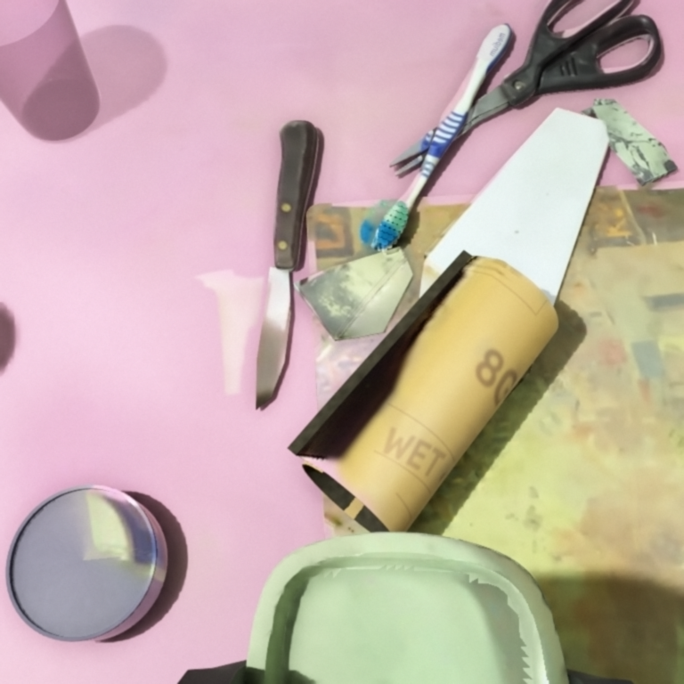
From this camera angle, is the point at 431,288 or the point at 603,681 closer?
the point at 603,681

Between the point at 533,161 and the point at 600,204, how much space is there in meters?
0.046

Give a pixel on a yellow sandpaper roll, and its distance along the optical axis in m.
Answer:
[432,372], 0.334 m

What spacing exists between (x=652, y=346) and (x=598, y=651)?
0.513 ft

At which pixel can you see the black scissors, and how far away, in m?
[569,67], 0.459 m

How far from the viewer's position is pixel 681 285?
0.410 meters

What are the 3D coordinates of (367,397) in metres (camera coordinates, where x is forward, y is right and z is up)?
(0.340, 0.012, -0.025)

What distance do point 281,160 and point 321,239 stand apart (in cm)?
5.5

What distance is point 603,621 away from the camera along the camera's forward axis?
0.347m

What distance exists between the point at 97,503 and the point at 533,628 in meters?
0.233

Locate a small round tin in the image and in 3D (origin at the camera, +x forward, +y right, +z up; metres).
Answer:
(78,579), at (0.344, -0.121, -0.109)

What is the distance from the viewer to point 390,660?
20.0 centimetres

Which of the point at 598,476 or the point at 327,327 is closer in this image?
the point at 598,476

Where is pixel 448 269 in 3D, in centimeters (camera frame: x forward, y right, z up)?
(37.2, 5.3, 3.6)

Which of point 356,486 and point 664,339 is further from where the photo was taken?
point 664,339

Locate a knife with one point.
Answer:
(295, 132)

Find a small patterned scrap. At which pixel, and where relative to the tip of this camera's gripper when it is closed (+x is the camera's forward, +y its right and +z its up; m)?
(624,126), offset (0.231, 0.152, 0.224)

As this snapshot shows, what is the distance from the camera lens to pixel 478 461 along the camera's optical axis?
377 millimetres

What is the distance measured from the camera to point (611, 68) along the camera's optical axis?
0.458 meters

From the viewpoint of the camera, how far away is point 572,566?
0.357 metres

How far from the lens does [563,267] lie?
0.412m

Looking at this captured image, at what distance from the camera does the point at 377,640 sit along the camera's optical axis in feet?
0.663
